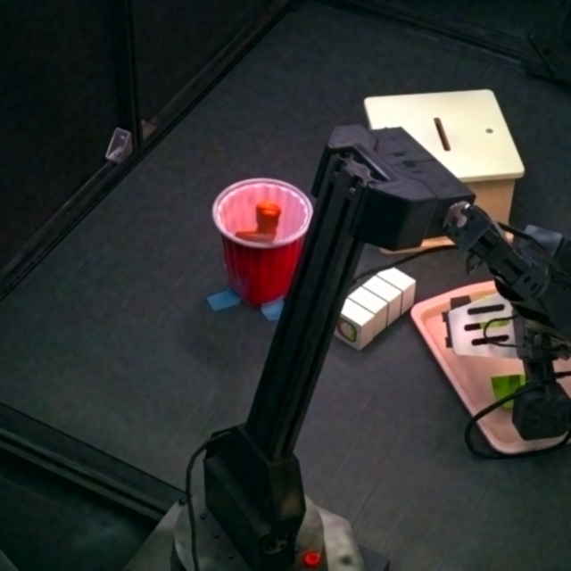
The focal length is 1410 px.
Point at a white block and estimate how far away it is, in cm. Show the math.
Position in the image: (380, 291)
Edges: (373, 276), (398, 316)
Size in the image = √((398 − 373)² + (316 − 276)²) = 47 px
Actual size ≈ 5.0 cm
Depth = focal length × actual size ÷ size in the image = 1410 × 5.0 ÷ 47 = 150.0 cm
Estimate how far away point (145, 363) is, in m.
1.44
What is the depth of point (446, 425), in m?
1.39
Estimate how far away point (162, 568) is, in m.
1.22
